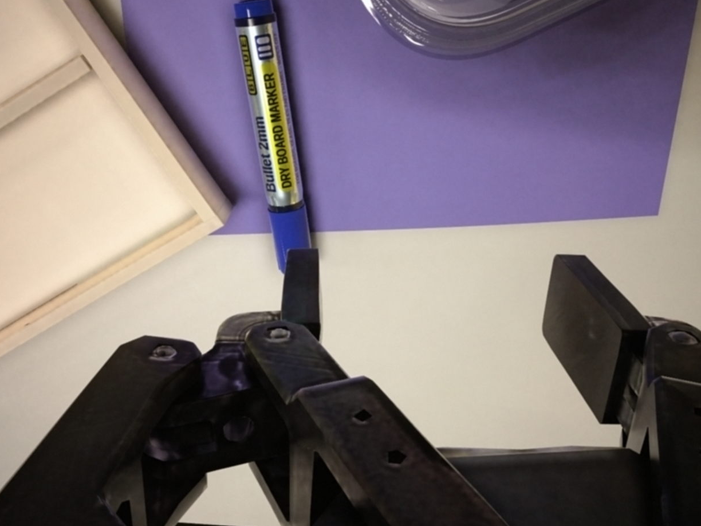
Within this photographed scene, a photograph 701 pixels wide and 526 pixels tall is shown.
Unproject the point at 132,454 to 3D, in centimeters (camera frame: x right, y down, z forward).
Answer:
(-2.9, 2.5, 9.4)

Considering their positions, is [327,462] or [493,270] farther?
[493,270]

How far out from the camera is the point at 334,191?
0.35 meters

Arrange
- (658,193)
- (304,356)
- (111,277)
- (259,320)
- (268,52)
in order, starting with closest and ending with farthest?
(304,356) → (259,320) → (268,52) → (111,277) → (658,193)

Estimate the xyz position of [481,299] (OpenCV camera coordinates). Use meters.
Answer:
(0.071, 0.020, 0.386)

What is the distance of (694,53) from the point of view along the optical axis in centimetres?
34.1

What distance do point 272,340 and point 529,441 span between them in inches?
13.72

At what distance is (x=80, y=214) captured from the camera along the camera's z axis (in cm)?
34.4

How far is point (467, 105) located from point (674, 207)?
127 millimetres

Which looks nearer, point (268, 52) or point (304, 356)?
point (304, 356)

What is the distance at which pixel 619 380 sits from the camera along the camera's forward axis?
13.6 centimetres

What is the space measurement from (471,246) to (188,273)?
148mm

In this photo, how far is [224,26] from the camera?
316mm

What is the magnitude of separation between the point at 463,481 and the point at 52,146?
0.30 metres

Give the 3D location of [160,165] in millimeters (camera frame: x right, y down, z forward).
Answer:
(-91, -46, 338)

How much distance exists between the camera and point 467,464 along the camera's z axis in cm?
9.6

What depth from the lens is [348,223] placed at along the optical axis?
1.180ft

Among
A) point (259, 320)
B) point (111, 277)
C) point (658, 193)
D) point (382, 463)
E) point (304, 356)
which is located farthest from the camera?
point (658, 193)

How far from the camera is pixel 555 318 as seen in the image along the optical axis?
0.533 feet

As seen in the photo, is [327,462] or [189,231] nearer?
[327,462]

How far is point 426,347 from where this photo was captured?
15.58 inches

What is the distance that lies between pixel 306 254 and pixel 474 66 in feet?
0.69

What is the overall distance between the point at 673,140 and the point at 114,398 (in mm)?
334
